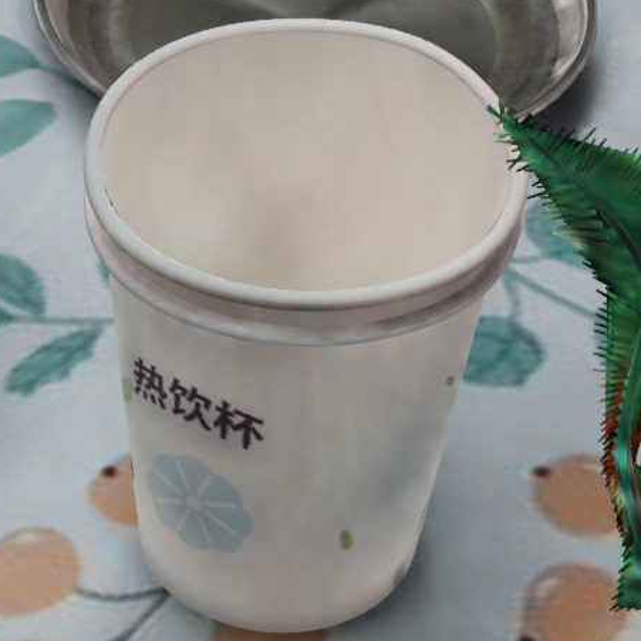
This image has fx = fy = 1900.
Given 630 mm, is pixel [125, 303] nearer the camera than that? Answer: Yep
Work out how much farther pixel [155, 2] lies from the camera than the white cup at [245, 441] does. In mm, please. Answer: 176 mm
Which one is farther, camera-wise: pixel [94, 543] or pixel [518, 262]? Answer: Pixel [518, 262]
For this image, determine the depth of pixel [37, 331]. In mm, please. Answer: 392 mm
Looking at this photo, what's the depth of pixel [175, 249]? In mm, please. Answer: 339 mm
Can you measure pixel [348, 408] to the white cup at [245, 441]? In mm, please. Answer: 18 mm
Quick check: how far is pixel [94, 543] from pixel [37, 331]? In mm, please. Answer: 58 mm
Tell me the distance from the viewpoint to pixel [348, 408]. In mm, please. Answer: 296 mm
